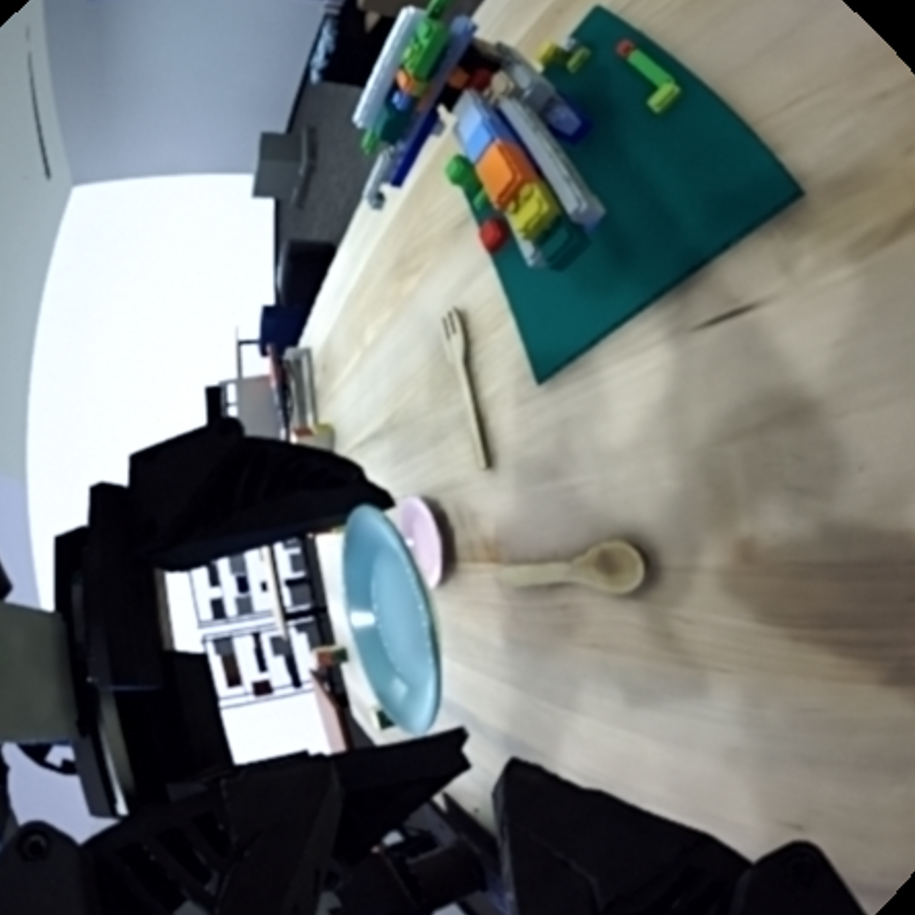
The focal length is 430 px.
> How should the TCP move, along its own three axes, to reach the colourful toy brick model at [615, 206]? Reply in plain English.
The hand-frame displacement from the fingertips to the colourful toy brick model at [615, 206] is 3.2 inches to the right, 6.6 inches up and 3.9 inches forward.
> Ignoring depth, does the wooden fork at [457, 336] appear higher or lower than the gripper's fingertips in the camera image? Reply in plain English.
The wooden fork at [457, 336] is higher in the camera image.
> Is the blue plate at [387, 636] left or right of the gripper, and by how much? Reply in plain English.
I'd say 0.6 inches to the left.
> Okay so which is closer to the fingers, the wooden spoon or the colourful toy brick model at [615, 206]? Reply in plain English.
The closer one is the wooden spoon.
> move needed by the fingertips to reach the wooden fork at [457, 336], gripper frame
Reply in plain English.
0.7 inches to the right, 4.7 inches up and 8.6 inches forward in the gripper frame.
